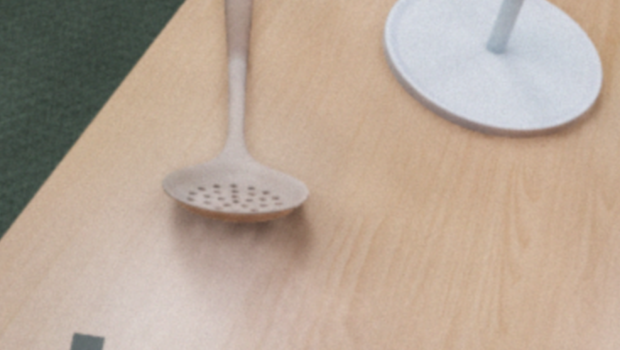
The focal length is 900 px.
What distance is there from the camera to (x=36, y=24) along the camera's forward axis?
1667 mm

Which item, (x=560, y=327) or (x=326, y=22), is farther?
(x=326, y=22)

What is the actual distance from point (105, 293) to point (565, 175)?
0.38 meters

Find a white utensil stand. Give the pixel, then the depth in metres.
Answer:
(548, 66), 0.822 metres

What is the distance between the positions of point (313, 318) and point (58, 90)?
41.70 inches

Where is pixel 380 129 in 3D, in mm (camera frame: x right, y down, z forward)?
(60, -38, 754)

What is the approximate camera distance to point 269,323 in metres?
0.62

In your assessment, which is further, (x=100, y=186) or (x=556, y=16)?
(x=556, y=16)

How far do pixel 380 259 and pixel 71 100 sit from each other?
3.326 feet

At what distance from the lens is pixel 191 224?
0.67 m

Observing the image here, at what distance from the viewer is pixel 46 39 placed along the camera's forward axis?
164.5cm

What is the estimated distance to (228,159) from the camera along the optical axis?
704 millimetres

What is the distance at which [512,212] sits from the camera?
71.0 centimetres

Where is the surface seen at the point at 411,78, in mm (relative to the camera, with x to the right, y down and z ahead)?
(89, -85, 784)

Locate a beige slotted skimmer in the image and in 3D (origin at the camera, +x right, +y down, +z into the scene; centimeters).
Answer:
(257, 200), at (-3.7, 1.9, 66.5)

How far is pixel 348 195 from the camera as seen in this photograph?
70.3cm

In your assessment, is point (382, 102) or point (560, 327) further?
point (382, 102)

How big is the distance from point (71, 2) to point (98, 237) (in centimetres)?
116.0

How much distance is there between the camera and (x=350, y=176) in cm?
71.6
